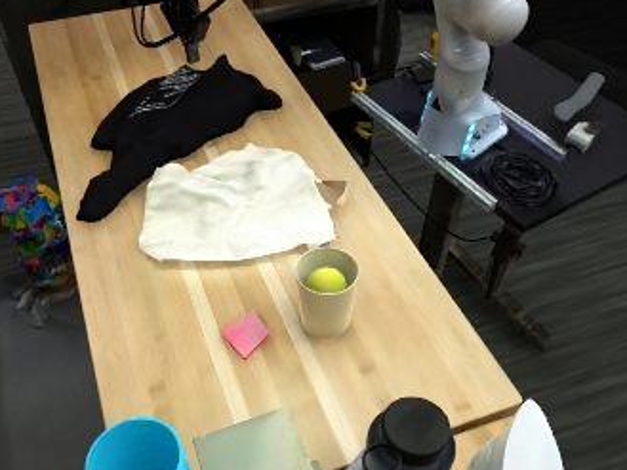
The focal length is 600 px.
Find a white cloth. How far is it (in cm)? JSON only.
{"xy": [262, 212], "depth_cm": 115.5}
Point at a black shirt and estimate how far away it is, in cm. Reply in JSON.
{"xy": [164, 132], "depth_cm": 125.3}
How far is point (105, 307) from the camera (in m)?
1.03
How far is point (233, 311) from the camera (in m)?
1.02
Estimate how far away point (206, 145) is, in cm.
131.9
